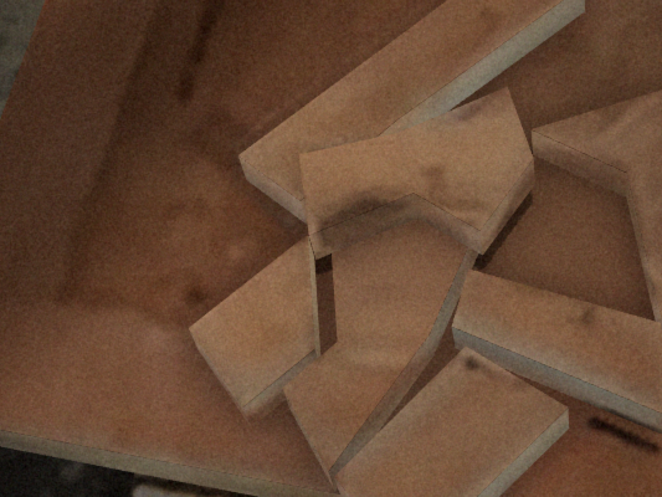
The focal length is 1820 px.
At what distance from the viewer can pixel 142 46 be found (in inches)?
21.18

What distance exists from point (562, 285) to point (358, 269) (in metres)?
0.05

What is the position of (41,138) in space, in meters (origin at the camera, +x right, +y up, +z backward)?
(-0.084, 0.032, -0.526)

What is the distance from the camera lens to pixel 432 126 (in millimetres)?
480

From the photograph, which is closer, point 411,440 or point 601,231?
point 411,440

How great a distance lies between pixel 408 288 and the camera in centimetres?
47.2

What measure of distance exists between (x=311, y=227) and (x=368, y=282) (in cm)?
2.1

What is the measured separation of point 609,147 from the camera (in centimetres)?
48.5

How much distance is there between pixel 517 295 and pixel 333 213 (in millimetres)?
52

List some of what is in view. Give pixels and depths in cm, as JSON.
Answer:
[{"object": "plywood offcut", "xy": [466, 442], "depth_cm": 44.8}]

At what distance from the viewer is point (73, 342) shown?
1.613 feet

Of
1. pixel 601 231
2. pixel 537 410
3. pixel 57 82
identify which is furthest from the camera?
pixel 57 82

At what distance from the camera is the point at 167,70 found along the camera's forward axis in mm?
533

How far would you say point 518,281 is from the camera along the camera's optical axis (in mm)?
483

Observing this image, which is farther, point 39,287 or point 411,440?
point 39,287

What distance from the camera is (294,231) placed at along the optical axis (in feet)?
1.64

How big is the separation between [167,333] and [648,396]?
130mm

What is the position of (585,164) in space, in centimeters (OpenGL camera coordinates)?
(6.9, 2.3, -48.9)
